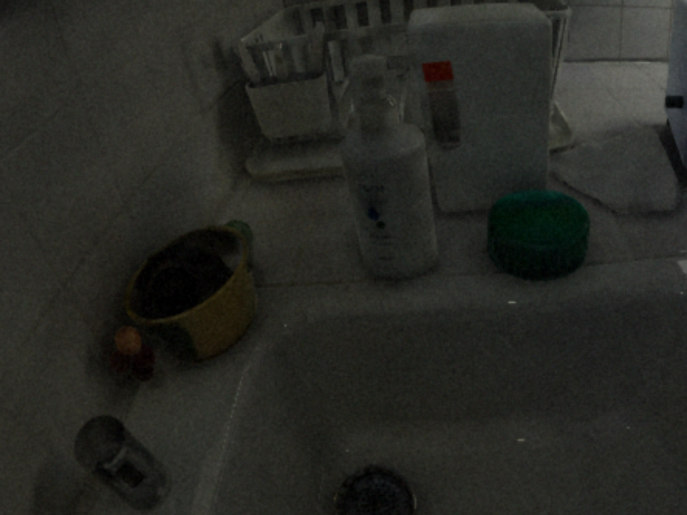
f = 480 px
Is the grey cloth near (x=641, y=167) out past 8.9 inches from the camera? Answer: yes
What's the camera depth reading for the green lid near (x=546, y=228)? Tell me briefly. Answer: About 15.6 inches from the camera.
is the white container near (x=506, y=48) further away than 30 inches from cam Answer: no
What's the distance to the point at (x=191, y=351) from the camera position? Tell me briefly. Answer: About 15.6 inches from the camera.
Does the yellow container near (x=192, y=305) lie beyond 7.7 inches of the camera? Answer: yes
